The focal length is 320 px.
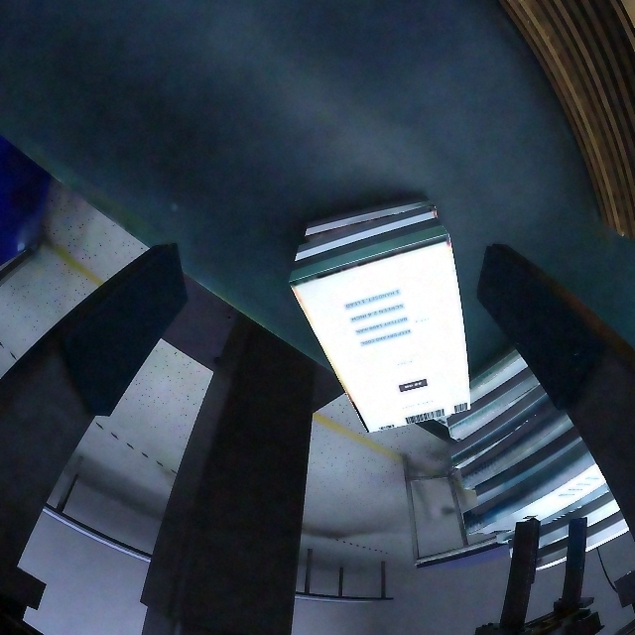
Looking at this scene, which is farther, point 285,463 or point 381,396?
point 285,463

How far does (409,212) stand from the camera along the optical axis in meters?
0.19

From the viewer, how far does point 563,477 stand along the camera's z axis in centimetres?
18.0

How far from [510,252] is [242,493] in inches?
13.56

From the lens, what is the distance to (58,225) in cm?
88.0

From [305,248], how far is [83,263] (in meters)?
1.17

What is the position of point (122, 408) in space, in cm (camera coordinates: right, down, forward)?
(-109.2, 50.9, 153.7)

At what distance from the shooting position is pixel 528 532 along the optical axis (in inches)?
6.81

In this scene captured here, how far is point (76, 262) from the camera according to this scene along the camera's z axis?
0.97m

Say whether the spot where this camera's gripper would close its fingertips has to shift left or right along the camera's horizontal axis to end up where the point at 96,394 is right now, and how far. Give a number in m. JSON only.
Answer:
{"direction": "left", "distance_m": 0.048}

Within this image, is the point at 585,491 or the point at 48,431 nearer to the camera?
the point at 48,431

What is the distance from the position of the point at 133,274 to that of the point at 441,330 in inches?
6.60

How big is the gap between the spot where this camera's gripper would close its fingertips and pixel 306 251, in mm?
108

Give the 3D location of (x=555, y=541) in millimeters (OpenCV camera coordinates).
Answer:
(274, 258, 237)

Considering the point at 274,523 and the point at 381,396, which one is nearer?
the point at 381,396

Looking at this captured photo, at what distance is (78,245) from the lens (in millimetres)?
930

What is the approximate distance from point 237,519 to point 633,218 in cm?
44.4

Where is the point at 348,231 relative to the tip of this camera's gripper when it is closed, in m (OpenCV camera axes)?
(0.015, -0.040, 0.104)

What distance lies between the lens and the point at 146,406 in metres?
1.49

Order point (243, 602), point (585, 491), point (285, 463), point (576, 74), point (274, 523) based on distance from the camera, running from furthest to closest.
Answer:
point (285, 463), point (274, 523), point (243, 602), point (585, 491), point (576, 74)

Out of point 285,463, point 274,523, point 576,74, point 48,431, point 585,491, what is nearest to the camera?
point 48,431

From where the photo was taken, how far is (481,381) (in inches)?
11.36

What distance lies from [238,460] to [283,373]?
0.17m

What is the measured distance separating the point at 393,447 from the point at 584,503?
4.589 ft

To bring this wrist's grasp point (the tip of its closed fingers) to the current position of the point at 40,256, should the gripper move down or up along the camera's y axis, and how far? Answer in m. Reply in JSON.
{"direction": "up", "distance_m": 0.234}

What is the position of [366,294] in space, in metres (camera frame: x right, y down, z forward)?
(0.027, -0.013, 0.174)

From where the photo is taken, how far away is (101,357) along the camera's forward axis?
5.6cm
